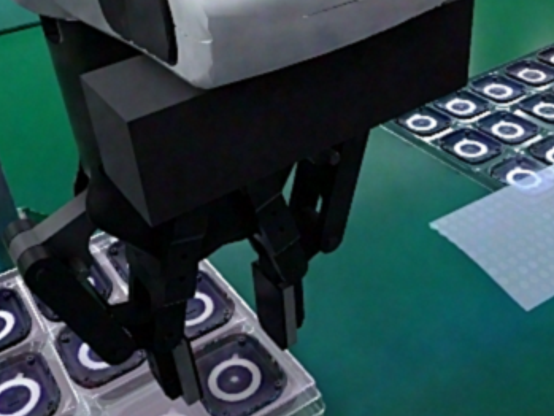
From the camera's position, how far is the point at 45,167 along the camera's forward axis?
1.857 feet

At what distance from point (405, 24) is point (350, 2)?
0.098 ft

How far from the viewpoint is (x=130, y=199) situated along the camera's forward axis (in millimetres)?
148

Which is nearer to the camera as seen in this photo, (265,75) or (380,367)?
(265,75)

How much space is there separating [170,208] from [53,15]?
0.063 metres

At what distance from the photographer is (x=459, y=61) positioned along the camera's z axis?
171 millimetres

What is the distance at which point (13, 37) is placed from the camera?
0.812m

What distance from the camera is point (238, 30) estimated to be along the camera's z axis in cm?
12.0

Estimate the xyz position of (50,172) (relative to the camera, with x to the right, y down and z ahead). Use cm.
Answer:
(-18.3, -2.9, 56.0)

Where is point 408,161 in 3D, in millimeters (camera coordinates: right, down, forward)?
(99, -36, 521)

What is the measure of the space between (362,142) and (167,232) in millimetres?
84

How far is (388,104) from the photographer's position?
16.4 centimetres

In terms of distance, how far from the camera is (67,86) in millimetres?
194

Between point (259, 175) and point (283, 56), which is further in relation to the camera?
point (259, 175)

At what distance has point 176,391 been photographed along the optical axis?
0.281 metres

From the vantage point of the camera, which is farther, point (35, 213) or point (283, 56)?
point (35, 213)

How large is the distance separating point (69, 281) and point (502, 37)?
1.980 ft
